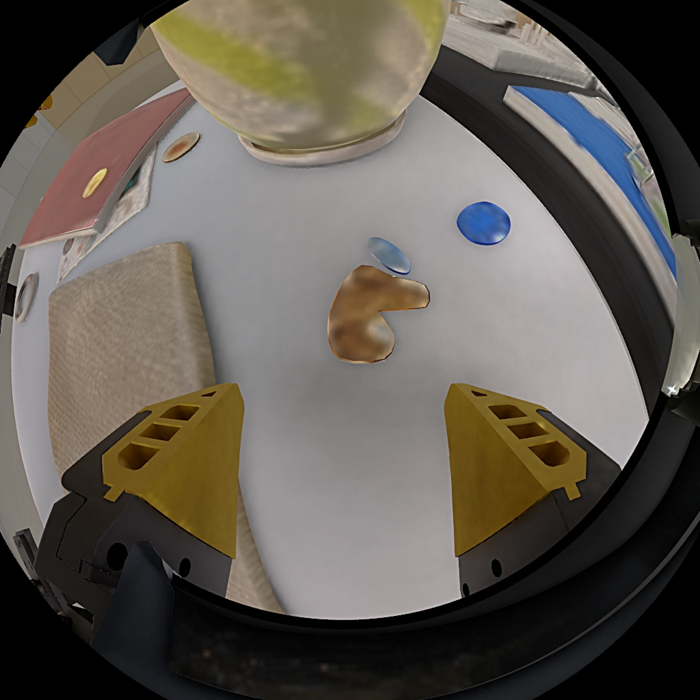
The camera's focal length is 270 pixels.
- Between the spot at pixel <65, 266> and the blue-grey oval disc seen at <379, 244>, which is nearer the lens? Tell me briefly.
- Closer: the blue-grey oval disc seen at <379, 244>
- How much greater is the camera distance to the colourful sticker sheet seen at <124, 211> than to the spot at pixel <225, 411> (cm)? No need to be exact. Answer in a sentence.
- The colourful sticker sheet seen at <124, 211> sits 9cm further back.
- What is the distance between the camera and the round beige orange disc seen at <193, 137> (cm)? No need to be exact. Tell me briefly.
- Looks like 18cm.
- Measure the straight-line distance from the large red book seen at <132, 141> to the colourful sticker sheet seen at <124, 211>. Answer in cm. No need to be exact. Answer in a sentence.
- They're about 13cm apart.
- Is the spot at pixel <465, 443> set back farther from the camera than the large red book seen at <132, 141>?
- no
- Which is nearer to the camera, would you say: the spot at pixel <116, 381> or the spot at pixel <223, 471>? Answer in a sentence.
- Pretty sure it's the spot at pixel <223, 471>.
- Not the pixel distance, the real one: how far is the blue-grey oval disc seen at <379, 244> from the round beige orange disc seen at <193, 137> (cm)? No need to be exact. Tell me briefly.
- Approximately 24cm.
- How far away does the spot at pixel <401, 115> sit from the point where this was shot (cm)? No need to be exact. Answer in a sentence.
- I'd estimate 15cm.
